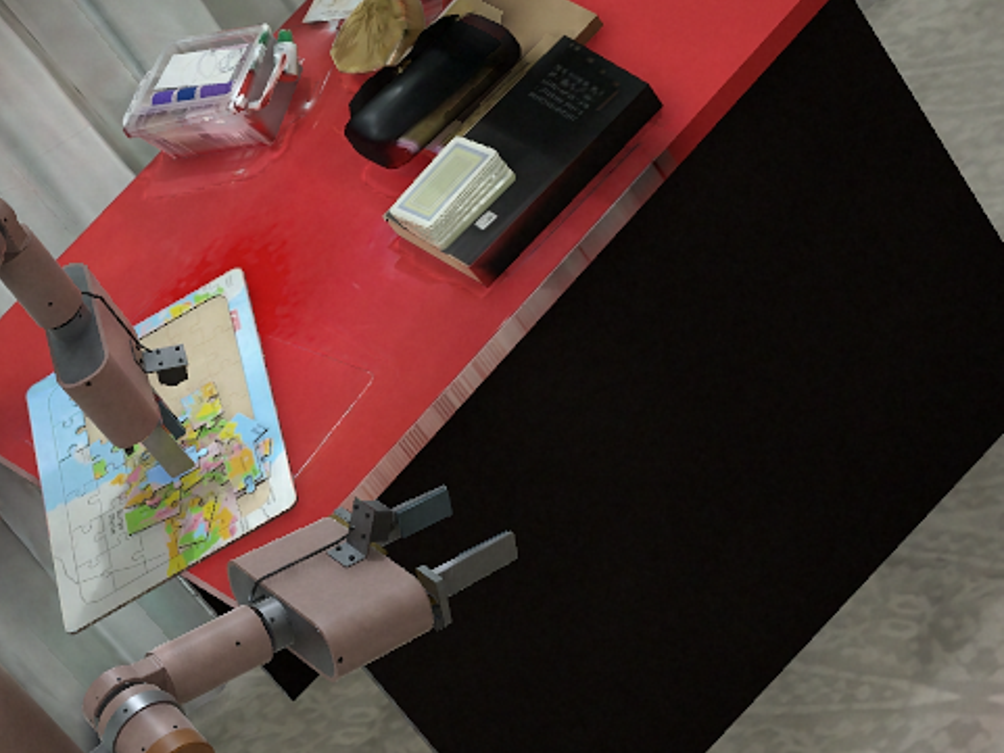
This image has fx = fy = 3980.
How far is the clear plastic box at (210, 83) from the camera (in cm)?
371.5
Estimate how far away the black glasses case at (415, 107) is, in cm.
339.3
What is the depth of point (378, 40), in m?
3.491
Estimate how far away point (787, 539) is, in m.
3.493
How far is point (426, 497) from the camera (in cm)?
287.7
